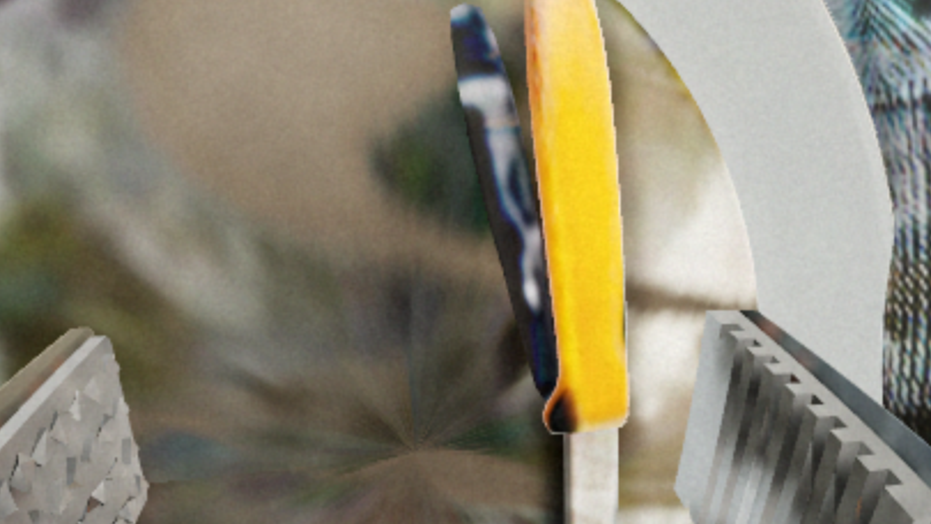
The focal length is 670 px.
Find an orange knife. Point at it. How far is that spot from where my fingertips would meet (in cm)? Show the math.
Where the fingertips would meet: at (417, 415), depth ≈ 7.4 cm
Orange knife: at (571, 157), depth ≈ 12.2 cm
Ahead = object depth - fingertip depth = 12.2 - 7.4 = 4.8 cm
Right of the fingertips ≈ 3.1 cm
Down from the fingertips ≈ -4.6 cm
Total distance = √(ahead² + right² + down²) = √(4.8² + 3.1² + (-4.6)²) = 7.3 cm
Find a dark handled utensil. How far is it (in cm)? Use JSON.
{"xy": [486, 136], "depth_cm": 12.1}
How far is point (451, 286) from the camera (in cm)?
12.2
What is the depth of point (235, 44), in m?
0.098
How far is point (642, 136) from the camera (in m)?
0.140
